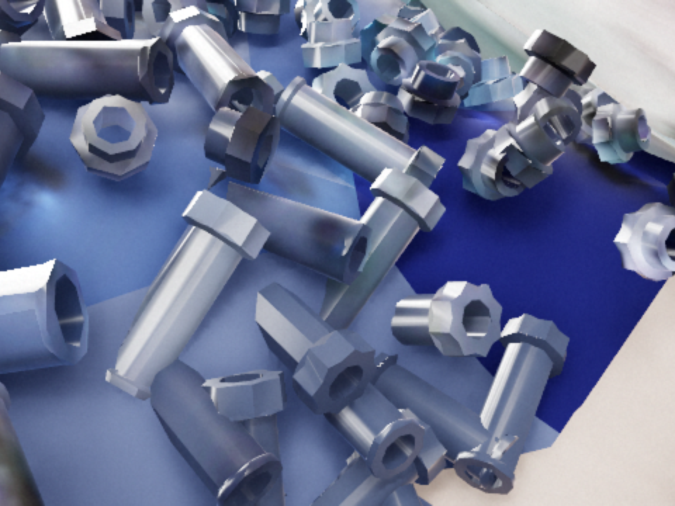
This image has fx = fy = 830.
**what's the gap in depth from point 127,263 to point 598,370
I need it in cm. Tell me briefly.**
Roughly 4.6cm.

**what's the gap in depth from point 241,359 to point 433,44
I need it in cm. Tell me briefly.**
Roughly 5.0cm.

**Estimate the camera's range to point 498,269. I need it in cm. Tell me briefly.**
About 23.1cm from the camera.

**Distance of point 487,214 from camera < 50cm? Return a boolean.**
true

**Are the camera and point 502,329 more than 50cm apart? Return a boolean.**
false

